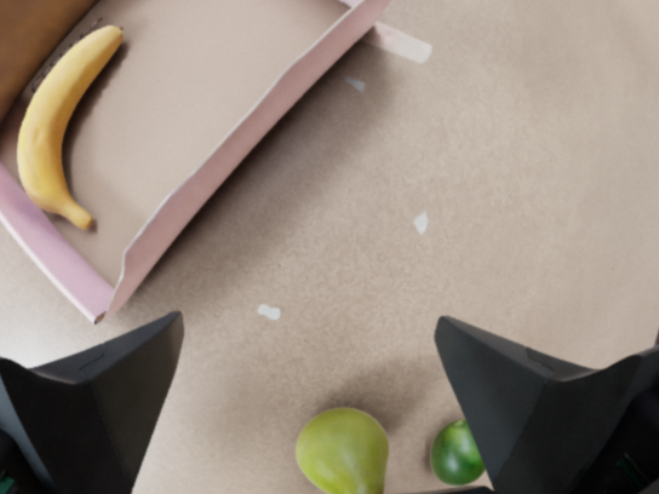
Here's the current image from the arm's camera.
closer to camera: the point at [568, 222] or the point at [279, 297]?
The point at [279, 297], I think.
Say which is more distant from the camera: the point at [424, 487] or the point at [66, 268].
That's the point at [424, 487].
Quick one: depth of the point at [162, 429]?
Roughly 252 millimeters from the viewpoint.
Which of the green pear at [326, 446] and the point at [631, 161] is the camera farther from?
The farther one is the point at [631, 161].
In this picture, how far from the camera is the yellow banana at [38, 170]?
Roughly 175 millimeters.
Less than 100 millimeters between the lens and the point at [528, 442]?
yep
